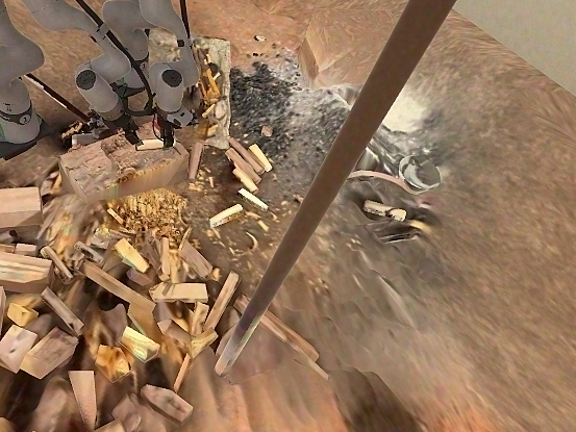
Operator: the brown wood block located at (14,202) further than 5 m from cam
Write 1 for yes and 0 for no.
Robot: 0
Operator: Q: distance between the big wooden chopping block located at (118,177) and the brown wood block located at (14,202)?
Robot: 0.4 m
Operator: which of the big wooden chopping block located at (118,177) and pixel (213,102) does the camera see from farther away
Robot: pixel (213,102)
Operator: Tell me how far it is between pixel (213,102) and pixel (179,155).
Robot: 0.5 m
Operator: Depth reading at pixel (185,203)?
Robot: 2.4 m
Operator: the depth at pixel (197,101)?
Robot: 2.6 m
